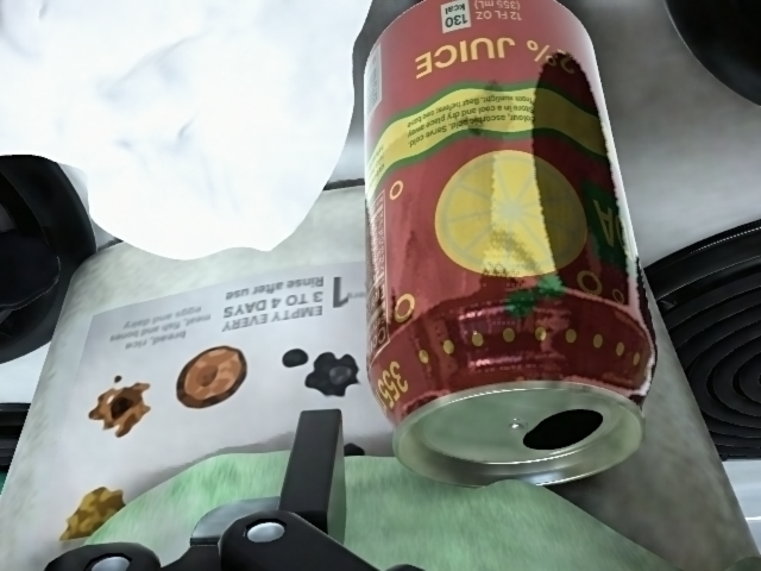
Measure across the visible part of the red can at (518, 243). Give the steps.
True size ≈ 6.2 cm
Endpoints: (365, 245), (634, 242)
Size in pixels = sqrt((634 - 365)^2 + (245 - 242)^2) = 269 px
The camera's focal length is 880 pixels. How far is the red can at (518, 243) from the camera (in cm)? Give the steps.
Distance from the camera = focal length * true size / size in pixels = 880 * 6.2 / 269 = 20.3 cm
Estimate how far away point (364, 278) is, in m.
0.270
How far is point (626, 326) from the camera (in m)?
0.182
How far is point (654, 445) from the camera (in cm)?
23.8
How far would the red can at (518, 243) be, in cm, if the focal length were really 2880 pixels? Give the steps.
Distance from the camera = focal length * true size / size in pixels = 2880 * 6.2 / 269 = 66.4 cm
